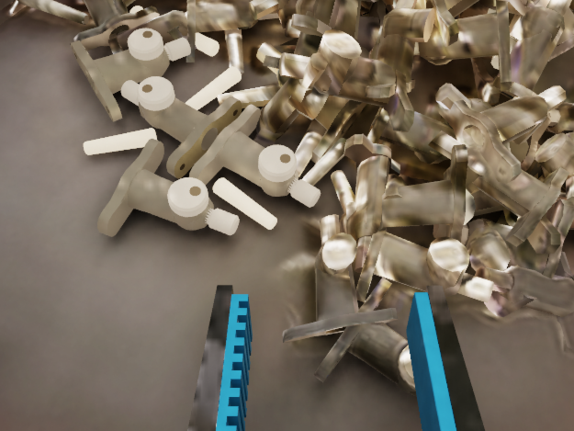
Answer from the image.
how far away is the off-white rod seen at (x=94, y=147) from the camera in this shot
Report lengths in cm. 20.7
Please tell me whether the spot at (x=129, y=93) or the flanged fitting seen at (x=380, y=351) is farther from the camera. spot at (x=129, y=93)
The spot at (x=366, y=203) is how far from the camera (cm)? 18.3
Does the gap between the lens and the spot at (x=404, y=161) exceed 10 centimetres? Yes.
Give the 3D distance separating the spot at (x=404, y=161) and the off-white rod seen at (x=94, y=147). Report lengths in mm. 116
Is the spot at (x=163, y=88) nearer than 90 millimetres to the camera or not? No.
